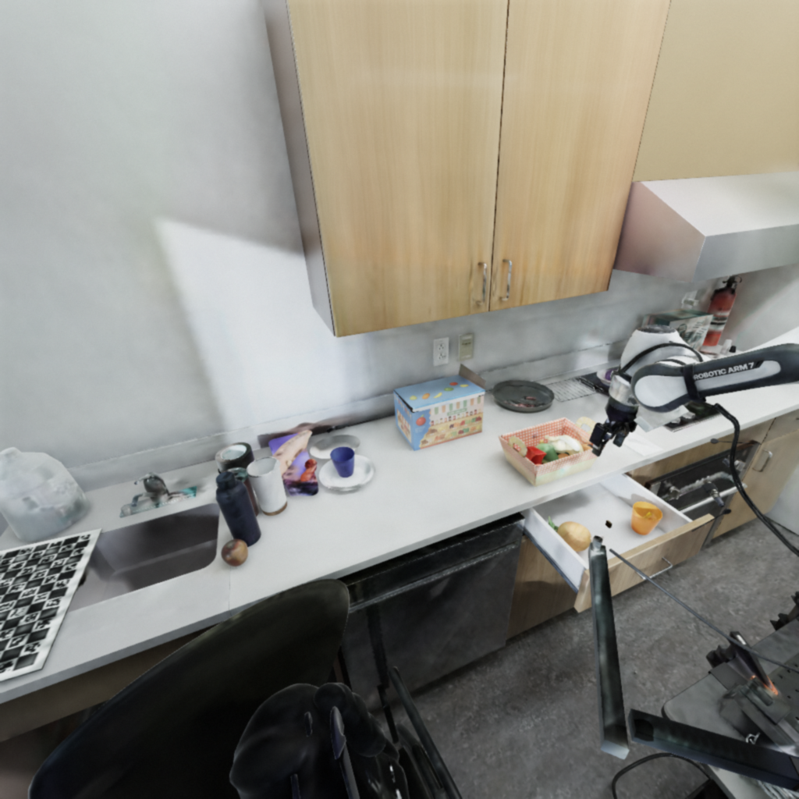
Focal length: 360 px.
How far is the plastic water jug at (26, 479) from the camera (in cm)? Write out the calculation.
Actual size ~ 27.3 cm
Edge pixels: (6, 448), (61, 531)
Size in pixels = sqrt((61 - 6)**2 + (531 - 448)**2) = 100 px
Depth = focal length * actual size / size in pixels = 360 * 27.3 / 100 = 98.3 cm
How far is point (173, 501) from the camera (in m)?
1.133
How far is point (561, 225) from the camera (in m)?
1.012
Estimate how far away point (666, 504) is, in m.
1.107
